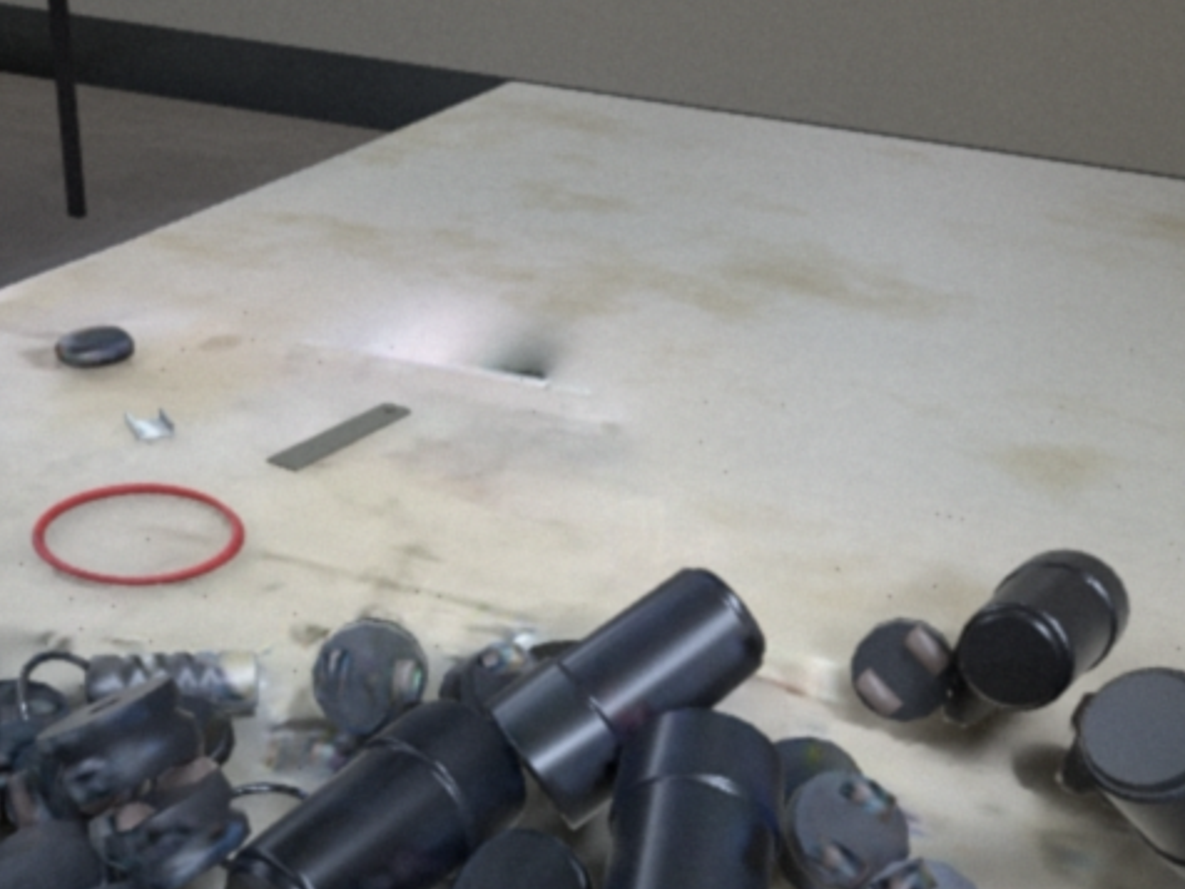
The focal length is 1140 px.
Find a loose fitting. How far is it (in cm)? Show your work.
Position in the image: (379, 651)
Edge pixels: (318, 702), (416, 640)
Apparent size = √((416 − 318)² + (702 − 640)²) = 116 px
Actual size ≈ 2.1 cm
Depth = focal length × actual size ÷ apparent size = 1140 × 2.1 ÷ 116 = 20.6 cm
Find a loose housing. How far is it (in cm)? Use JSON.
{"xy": [648, 648], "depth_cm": 18.2}
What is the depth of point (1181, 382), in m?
0.482
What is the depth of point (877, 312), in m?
0.524
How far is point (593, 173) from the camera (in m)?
0.747
